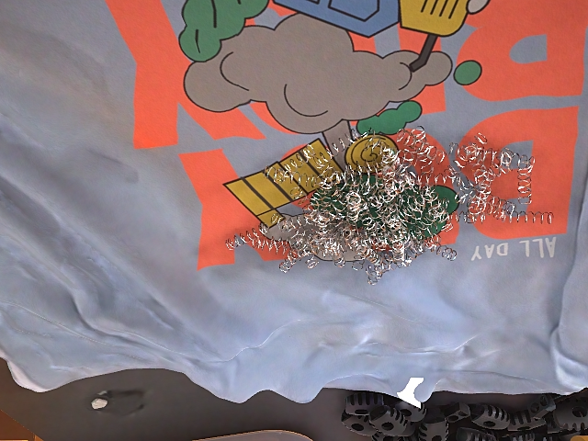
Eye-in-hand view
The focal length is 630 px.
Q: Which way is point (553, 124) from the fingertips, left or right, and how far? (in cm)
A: Estimate: 8.6 centimeters to the right.
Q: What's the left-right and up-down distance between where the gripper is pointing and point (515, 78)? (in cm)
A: 6.9 centimeters to the right and 3.2 centimeters up, roughly.
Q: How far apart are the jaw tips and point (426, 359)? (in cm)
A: 23.8 centimeters away.
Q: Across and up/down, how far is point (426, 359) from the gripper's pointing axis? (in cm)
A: Aligning the claw with point (426, 359) in gripper coordinates takes 6.4 centimeters to the right and 12.1 centimeters down.
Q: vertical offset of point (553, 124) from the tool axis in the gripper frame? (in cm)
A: Jog 1.6 centimeters up.
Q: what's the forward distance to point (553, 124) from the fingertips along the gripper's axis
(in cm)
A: About 13.8 centimeters, forward only.
